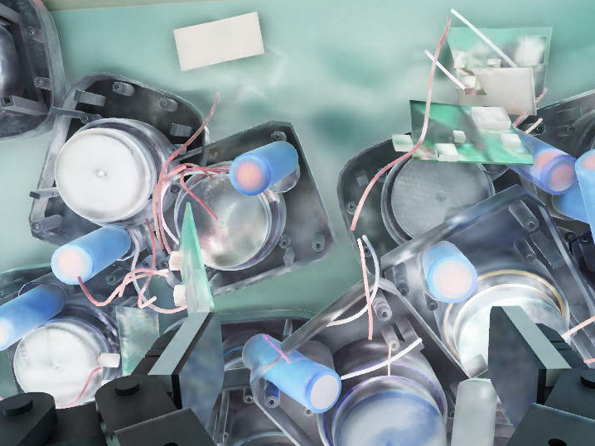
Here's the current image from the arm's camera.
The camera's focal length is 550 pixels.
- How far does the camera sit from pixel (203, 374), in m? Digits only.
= 0.134
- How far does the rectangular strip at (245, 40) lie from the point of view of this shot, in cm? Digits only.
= 33.6
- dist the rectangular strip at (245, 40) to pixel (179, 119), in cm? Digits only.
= 6.3
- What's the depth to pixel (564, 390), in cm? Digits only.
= 9.8
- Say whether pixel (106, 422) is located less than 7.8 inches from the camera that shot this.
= yes
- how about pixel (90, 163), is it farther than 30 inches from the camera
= no
